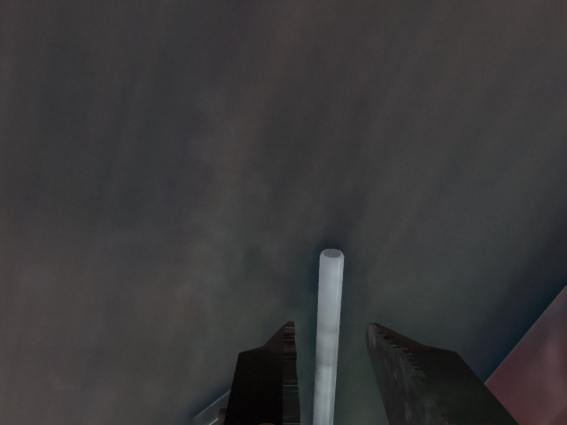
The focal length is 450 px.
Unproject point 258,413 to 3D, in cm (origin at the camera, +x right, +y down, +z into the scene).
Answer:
(-0.4, 3.3, 7.4)

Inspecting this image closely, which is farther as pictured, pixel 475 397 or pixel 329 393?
pixel 329 393

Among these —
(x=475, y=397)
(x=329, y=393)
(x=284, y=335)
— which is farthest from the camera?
(x=329, y=393)

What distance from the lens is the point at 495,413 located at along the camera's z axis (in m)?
0.073

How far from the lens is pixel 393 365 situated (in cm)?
9.9

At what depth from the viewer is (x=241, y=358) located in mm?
93

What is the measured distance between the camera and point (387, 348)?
105 millimetres

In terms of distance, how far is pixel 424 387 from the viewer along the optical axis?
0.081m

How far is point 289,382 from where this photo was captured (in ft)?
0.271

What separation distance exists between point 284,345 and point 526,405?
7.5 cm

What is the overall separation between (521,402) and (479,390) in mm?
61

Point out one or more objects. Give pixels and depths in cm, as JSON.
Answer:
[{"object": "thin whitish-gray stick", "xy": [323, 412], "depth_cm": 14.4}]

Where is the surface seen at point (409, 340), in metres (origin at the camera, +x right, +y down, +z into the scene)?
(0.030, 0.030, 0.106)

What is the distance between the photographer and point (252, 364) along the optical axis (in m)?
0.090

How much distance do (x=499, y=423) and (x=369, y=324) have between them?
0.057m

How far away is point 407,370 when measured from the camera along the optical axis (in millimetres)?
87

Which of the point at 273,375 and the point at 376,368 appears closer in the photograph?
the point at 273,375
